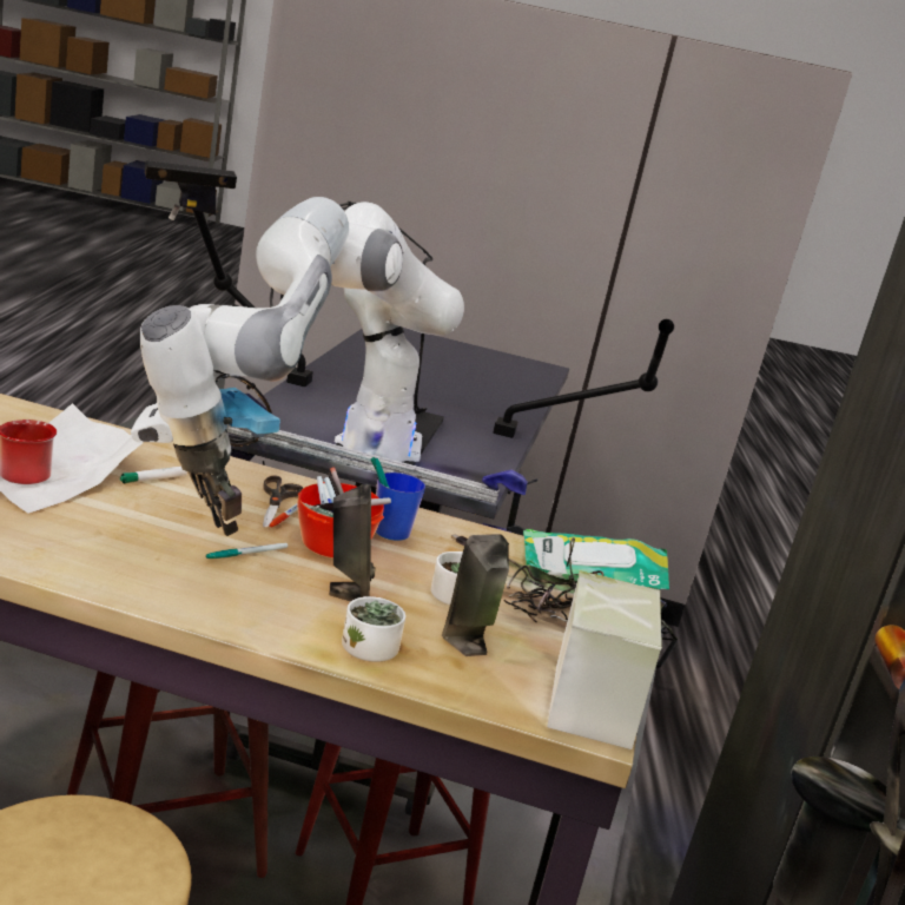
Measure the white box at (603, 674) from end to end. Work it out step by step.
True size ≈ 21.6 cm
Opposite edges: (588, 738), (626, 582)
Size in the image = √((626 - 588)² + (738 - 582)²) = 161 px
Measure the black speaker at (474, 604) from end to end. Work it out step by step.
True size ≈ 18.0 cm
Opposite edges: (462, 653), (492, 533)
Size in the image = √((492 - 462)² + (653 - 533)²) = 124 px
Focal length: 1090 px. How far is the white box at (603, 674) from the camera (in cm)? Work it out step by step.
Distance from the camera = focal length × true size / size in the image = 1090 × 21.6 / 161 = 146.2 cm
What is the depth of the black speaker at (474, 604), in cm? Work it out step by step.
Distance from the camera = focal length × true size / size in the image = 1090 × 18.0 / 124 = 158.2 cm
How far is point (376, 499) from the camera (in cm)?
175.0
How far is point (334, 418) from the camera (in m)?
2.45
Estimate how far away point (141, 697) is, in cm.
210.8
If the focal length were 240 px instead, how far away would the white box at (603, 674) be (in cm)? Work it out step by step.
Distance from the camera = focal length × true size / size in the image = 240 × 21.6 / 161 = 32.2 cm
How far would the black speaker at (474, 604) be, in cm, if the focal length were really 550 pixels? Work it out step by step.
Distance from the camera = focal length × true size / size in the image = 550 × 18.0 / 124 = 79.8 cm
